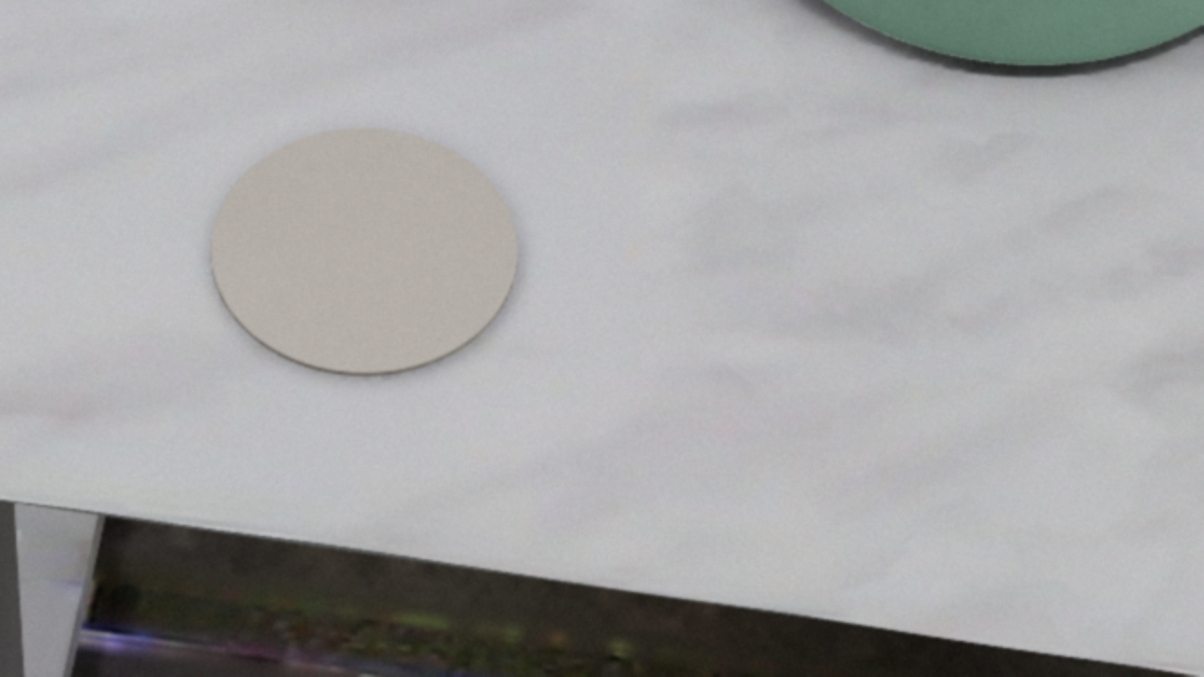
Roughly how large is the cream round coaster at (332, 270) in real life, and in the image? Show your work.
True size ≈ 12.6 cm
Edge pixels: (210, 252), (517, 252)
Apparent size = 517 − 210 = 307 px
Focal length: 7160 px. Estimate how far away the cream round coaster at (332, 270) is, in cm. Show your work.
Distance from the camera = focal length × true size / apparent size = 7160 × 12.6 / 307 = 293.9 cm
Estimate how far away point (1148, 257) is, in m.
2.93
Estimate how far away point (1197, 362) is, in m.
2.90
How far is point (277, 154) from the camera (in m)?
2.97
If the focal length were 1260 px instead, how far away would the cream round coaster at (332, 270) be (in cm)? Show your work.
Distance from the camera = focal length × true size / apparent size = 1260 × 12.6 / 307 = 51.7 cm
